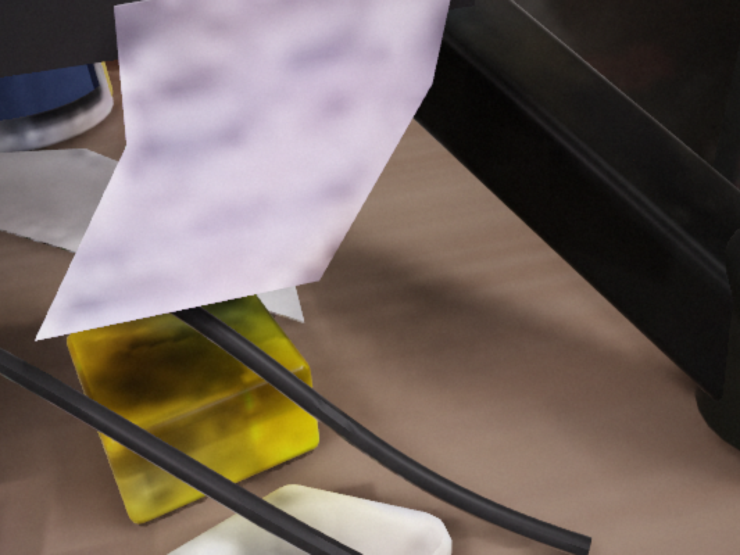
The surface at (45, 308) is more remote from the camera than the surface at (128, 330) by 7 cm.
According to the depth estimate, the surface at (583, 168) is 22 cm from the camera.
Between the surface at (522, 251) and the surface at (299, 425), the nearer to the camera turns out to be the surface at (299, 425).
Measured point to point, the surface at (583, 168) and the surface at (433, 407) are 9 cm apart.
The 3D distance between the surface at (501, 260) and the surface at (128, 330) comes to 16 cm.
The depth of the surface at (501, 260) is 33 cm.
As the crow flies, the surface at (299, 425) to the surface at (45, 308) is 14 cm.
